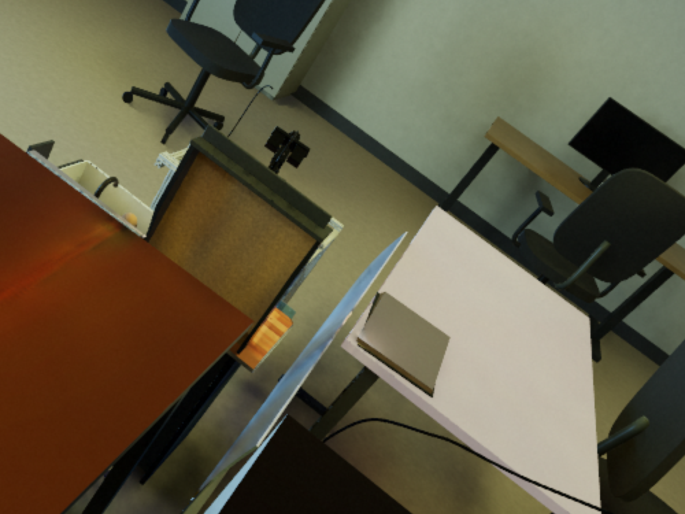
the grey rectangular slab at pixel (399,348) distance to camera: 1.69 metres
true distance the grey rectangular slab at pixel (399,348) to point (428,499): 1.08 metres
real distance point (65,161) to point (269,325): 1.58 metres
